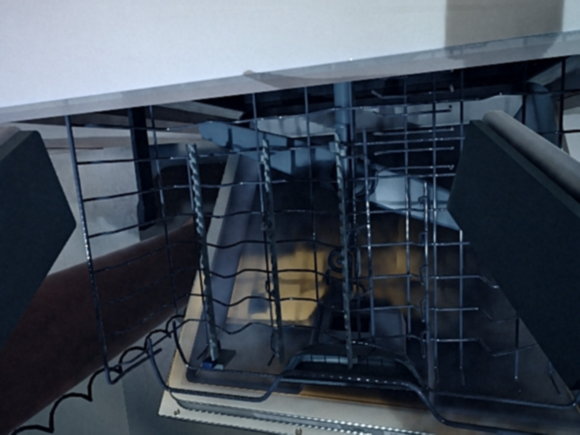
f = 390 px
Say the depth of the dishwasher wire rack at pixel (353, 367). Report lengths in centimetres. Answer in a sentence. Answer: Measured from the camera, the dishwasher wire rack at pixel (353, 367) is 48.7 centimetres away.
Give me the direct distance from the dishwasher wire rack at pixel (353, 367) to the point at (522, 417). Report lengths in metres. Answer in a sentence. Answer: Measured point to point, the dishwasher wire rack at pixel (353, 367) and the point at (522, 417) are 0.191 metres apart.
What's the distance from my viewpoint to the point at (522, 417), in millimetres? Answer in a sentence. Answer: Looking through the camera, the point at (522, 417) is about 441 millimetres away.
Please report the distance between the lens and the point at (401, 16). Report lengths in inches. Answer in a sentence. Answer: Seen from the camera, the point at (401, 16) lies at a depth of 5.1 inches.
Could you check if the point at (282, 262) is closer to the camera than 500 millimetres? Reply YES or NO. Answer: NO
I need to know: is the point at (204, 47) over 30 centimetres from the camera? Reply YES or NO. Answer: NO
